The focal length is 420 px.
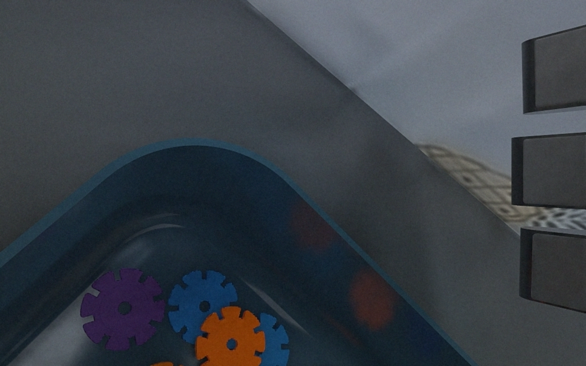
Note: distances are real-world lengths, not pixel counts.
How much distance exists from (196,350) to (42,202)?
8.8 centimetres

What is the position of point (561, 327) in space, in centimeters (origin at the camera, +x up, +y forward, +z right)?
(-10.8, 31.1, 19.9)

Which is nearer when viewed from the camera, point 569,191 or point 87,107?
point 569,191

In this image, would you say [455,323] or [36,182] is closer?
[36,182]

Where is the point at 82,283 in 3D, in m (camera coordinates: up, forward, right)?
(-0.040, 0.167, -0.084)

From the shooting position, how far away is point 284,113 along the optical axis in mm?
245

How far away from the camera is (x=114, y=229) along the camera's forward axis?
0.176 metres

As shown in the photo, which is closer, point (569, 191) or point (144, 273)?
point (569, 191)

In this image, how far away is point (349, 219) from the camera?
0.805ft

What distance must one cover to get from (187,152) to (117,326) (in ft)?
0.258

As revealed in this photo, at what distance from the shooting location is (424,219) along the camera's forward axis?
275 mm

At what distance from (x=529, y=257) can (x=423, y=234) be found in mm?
101

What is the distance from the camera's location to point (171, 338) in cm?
17.8

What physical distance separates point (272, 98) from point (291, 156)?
0.119ft

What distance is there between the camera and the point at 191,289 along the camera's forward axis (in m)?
0.185

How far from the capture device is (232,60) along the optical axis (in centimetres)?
23.8

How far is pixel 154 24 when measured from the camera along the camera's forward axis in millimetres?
220
